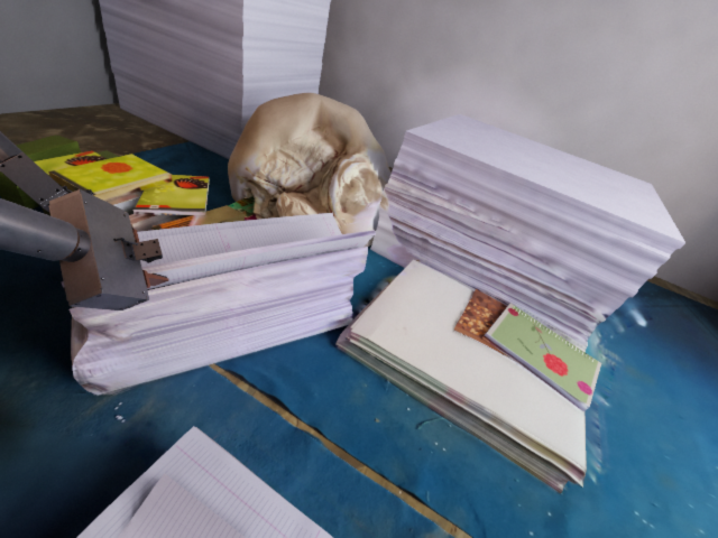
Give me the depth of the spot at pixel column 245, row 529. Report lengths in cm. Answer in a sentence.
The estimated depth of the spot at pixel column 245, row 529 from the camera is 48.2 cm.

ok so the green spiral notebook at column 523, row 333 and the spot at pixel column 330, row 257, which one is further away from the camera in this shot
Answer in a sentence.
When the green spiral notebook at column 523, row 333 and the spot at pixel column 330, row 257 are compared by camera distance, the farther is the green spiral notebook at column 523, row 333.

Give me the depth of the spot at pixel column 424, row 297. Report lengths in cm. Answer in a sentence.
The spot at pixel column 424, row 297 has a depth from the camera of 103.3 cm.

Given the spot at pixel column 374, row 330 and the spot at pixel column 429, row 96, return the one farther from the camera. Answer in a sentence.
In this photo, of the spot at pixel column 374, row 330 and the spot at pixel column 429, row 96, the more distant one is the spot at pixel column 429, row 96.

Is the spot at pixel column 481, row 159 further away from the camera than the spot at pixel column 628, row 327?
No

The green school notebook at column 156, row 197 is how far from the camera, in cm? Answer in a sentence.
The picture puts the green school notebook at column 156, row 197 at a depth of 94.0 cm.

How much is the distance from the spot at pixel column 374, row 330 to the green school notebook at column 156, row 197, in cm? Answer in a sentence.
The spot at pixel column 374, row 330 and the green school notebook at column 156, row 197 sit about 71.6 cm from each other.

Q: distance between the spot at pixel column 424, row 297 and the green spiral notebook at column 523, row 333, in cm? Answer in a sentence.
The estimated distance from the green spiral notebook at column 523, row 333 to the spot at pixel column 424, row 297 is 30.2 cm.

